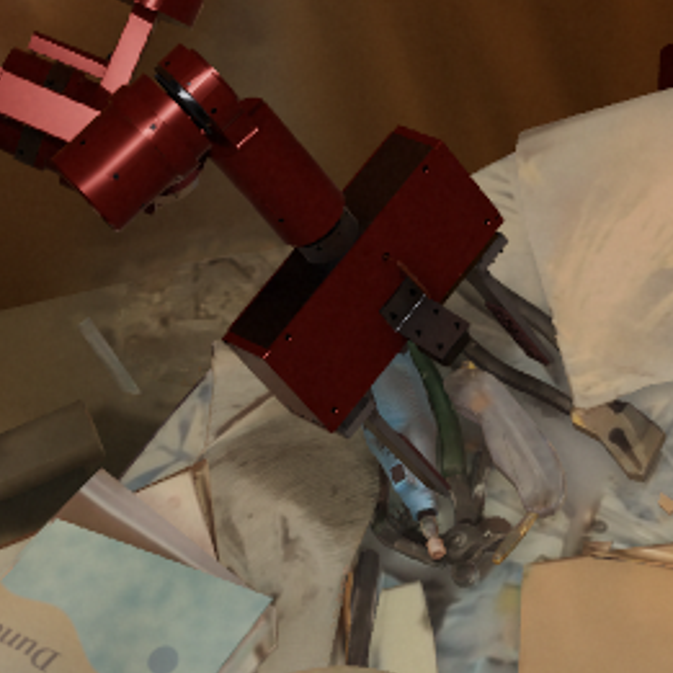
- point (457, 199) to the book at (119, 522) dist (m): 0.35
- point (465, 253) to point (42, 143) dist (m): 0.29
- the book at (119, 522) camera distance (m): 1.99
